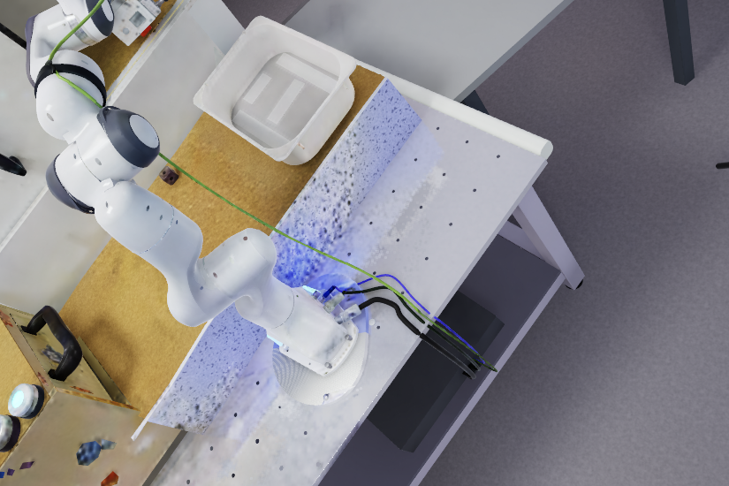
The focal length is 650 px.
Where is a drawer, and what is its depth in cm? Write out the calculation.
Pixel: (65, 350)
Edge pixels: (43, 368), (80, 345)
Size in pixels = sqrt((80 - 43)^2 + (368 - 345)^2) = 44 px
Physical size: about 9.4 cm
Depth = focal length * physical size / size in pixels = 650 * 9.4 / 44 = 138.9 cm
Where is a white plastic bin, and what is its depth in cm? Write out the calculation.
Pixel: (289, 75)
Edge pixels: (246, 139), (315, 39)
Size in pixels = sqrt((315 - 246)^2 + (139 - 39)^2) = 121 px
Physical size: about 31.6 cm
Depth = focal length * physical size / size in pixels = 650 * 31.6 / 121 = 169.8 cm
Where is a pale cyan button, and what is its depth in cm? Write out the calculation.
Pixel: (26, 405)
Edge pixels: (22, 417), (30, 384)
Size in pixels = sqrt((30 - 22)^2 + (417 - 384)^2) = 34 px
Physical size: about 6.6 cm
Depth = focal length * physical size / size in pixels = 650 * 6.6 / 34 = 126.2 cm
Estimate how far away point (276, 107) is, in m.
1.67
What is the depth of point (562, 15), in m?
2.56
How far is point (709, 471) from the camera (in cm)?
176.0
